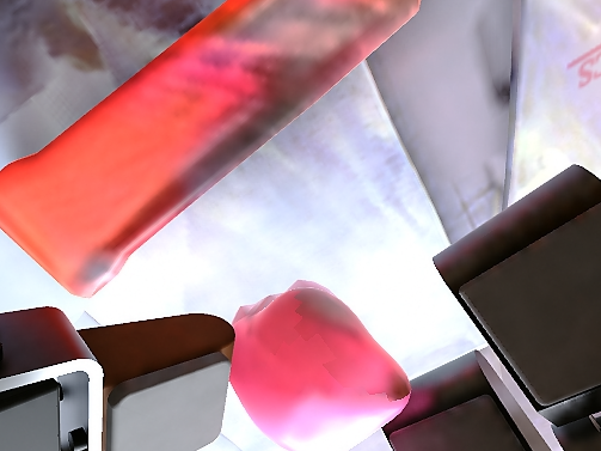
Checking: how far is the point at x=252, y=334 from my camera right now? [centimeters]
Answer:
Maybe 8.1 cm.
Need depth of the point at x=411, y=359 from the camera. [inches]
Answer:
That's 5.6 in.
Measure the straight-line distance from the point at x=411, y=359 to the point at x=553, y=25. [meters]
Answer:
I get 0.118 m.
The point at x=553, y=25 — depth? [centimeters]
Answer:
Approximately 10.8 cm.
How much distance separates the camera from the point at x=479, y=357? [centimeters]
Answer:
That's 8.5 cm.
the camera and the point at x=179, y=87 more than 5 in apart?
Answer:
No
